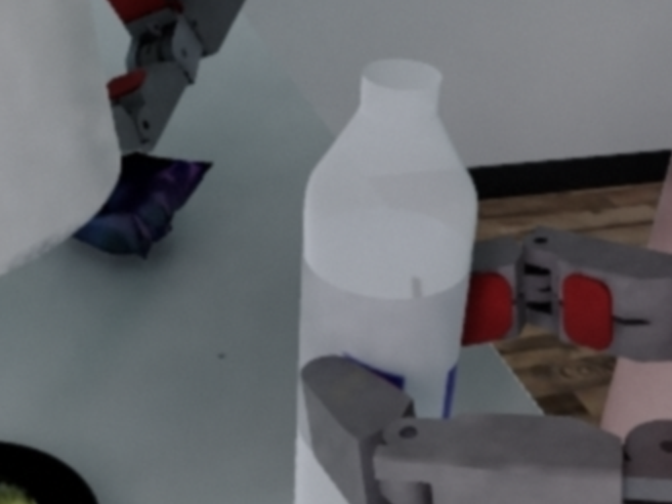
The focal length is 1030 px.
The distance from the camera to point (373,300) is 13.6in.
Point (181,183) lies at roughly 26.4in from the camera.
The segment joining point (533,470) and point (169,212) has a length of 16.8in.
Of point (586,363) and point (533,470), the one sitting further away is point (586,363).
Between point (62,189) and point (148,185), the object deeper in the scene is point (148,185).
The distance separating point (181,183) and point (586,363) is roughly 54.2in.
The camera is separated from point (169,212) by 26.6in.
